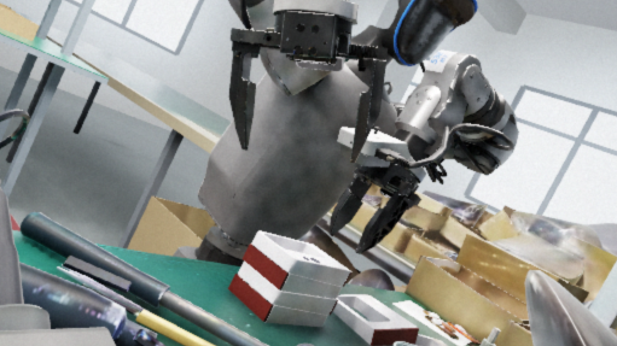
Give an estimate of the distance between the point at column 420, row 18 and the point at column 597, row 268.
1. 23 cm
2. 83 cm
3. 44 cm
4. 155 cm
2.
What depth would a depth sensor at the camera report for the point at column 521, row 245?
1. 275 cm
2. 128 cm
2.
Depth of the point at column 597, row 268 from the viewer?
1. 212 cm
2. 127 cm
2.
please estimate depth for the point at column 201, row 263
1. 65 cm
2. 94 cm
1.
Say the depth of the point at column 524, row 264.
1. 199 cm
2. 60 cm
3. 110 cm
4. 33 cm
3.
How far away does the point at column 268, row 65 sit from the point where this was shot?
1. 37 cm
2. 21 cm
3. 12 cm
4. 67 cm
4.
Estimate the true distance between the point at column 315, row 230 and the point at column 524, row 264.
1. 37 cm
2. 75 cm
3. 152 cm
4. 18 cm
2.
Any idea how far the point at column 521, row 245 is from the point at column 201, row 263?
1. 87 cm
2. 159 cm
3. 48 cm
1.
